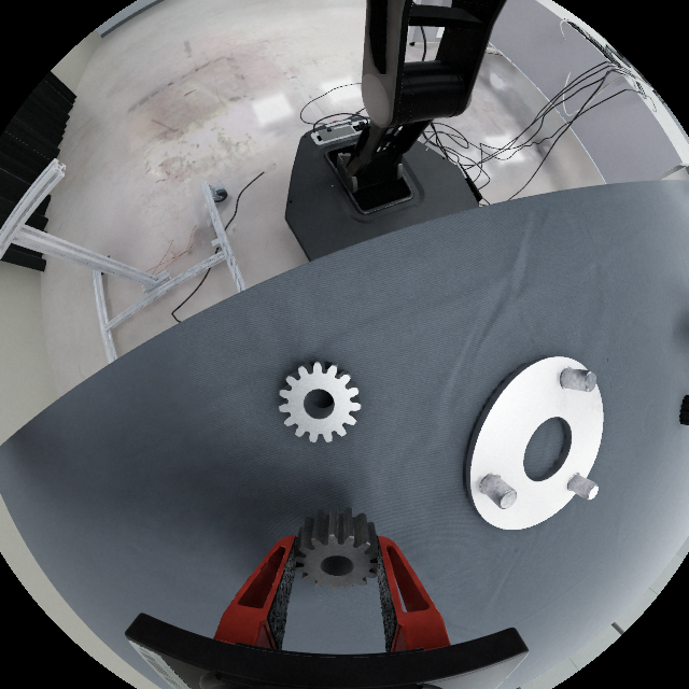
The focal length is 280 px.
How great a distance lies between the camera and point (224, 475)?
6.28 inches

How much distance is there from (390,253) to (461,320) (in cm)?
6.1

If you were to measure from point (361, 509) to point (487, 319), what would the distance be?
0.489 ft

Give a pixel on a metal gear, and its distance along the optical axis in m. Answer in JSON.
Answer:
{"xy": [335, 549], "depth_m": 0.100}

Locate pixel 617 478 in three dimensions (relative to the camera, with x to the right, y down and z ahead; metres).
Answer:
(0.284, 0.139, 0.162)

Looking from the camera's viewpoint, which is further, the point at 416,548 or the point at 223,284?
the point at 223,284

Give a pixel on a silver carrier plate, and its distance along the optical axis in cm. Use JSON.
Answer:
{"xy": [502, 466], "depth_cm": 15.3}

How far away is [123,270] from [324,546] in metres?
1.067

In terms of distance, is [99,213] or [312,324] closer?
[312,324]

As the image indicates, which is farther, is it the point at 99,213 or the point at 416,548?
the point at 99,213

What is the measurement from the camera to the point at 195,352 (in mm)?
160

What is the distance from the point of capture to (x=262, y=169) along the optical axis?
108.9cm

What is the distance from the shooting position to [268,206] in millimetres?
1087

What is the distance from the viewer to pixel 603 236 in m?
0.165

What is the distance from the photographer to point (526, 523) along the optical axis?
0.152m

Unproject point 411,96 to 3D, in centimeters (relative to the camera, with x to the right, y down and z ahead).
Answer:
(10.3, -37.9, 29.5)

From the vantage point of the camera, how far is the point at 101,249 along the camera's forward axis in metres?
1.077

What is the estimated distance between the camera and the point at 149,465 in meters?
0.159

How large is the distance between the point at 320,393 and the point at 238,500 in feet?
0.318
